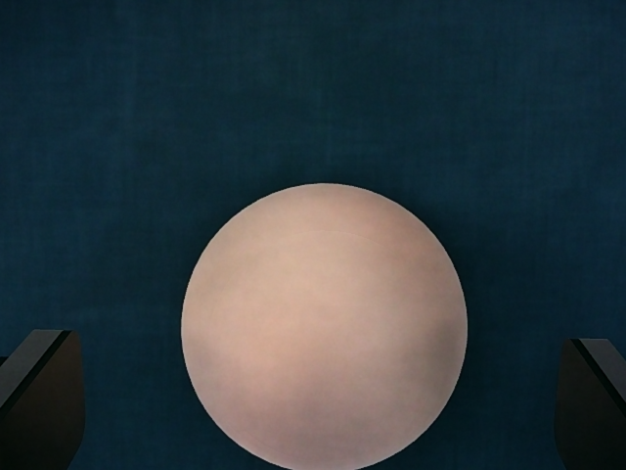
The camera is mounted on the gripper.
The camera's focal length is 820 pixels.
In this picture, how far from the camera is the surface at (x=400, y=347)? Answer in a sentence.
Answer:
The estimated depth of the surface at (x=400, y=347) from the camera is 5.9 inches.
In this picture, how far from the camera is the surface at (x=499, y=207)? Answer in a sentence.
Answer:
The estimated depth of the surface at (x=499, y=207) from the camera is 8.0 inches.
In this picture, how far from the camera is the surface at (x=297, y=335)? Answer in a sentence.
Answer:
The estimated depth of the surface at (x=297, y=335) from the camera is 5.8 inches.
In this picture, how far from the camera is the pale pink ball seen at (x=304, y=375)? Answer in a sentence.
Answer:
The estimated depth of the pale pink ball seen at (x=304, y=375) from the camera is 5.8 inches.
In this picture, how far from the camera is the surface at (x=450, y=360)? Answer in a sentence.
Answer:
The estimated depth of the surface at (x=450, y=360) from the camera is 6.3 inches.
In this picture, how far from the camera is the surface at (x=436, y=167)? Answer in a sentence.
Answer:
The estimated depth of the surface at (x=436, y=167) from the camera is 8.0 inches.
